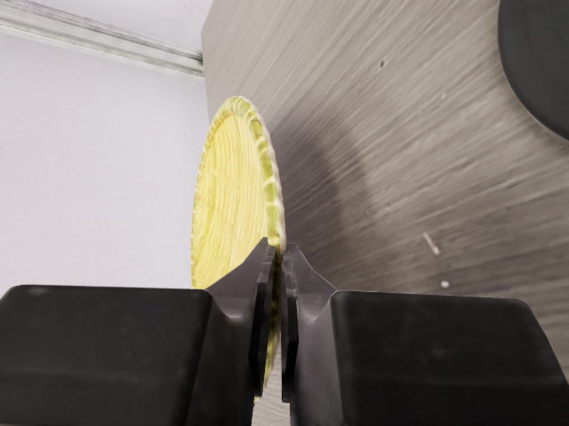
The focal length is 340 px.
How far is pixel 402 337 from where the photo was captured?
3.3cm

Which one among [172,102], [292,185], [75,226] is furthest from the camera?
[172,102]

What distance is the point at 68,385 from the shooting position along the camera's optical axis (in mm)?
29

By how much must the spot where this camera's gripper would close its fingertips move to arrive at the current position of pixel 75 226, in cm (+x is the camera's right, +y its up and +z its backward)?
(-23.0, -0.6, -24.0)

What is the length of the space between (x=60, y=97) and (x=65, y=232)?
0.177 meters

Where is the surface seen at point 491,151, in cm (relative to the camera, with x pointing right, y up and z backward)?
(7.7, 2.3, -12.9)

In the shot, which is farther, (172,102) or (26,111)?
(172,102)

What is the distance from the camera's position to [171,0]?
44.7cm

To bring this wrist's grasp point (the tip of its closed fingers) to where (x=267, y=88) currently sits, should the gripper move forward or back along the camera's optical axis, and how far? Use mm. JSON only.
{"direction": "forward", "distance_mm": 143}

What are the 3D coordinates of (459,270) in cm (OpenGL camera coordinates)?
(7.0, -2.3, -13.7)

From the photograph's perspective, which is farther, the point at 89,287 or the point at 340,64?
the point at 340,64

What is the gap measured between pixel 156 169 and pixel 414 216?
38.2cm

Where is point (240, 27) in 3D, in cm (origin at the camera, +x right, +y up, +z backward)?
(-4.4, 18.5, -34.1)

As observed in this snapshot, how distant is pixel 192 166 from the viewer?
1.593ft

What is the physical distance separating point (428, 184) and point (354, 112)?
66 mm

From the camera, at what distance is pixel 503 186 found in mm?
124

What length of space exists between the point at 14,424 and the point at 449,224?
0.479 feet

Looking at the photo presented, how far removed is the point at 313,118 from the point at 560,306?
16.5 cm

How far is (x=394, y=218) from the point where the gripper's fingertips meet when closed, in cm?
6.1

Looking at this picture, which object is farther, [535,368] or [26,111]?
[26,111]

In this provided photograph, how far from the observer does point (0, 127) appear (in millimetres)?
382

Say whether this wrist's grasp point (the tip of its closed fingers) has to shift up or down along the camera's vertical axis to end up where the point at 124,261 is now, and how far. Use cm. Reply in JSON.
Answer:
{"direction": "down", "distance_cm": 4.6}

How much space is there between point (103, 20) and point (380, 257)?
0.493 meters

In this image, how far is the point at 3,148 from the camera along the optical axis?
376 millimetres

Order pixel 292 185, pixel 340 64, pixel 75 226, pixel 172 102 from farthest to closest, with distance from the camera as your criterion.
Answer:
1. pixel 172 102
2. pixel 75 226
3. pixel 292 185
4. pixel 340 64

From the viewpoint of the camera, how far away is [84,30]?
0.442m

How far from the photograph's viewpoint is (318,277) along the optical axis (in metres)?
0.101
